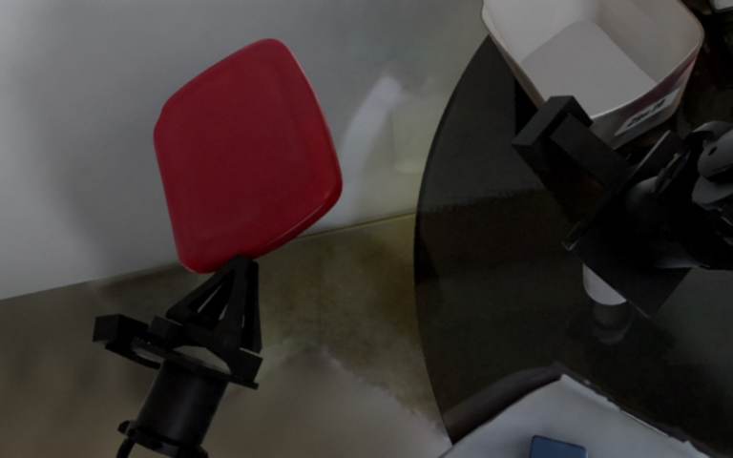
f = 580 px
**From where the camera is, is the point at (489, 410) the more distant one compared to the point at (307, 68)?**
no

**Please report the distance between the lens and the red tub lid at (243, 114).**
around 57.2 centimeters

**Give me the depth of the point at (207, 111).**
around 58.7 centimeters

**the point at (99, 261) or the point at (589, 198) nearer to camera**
the point at (589, 198)

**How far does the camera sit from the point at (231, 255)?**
around 51.2 centimeters

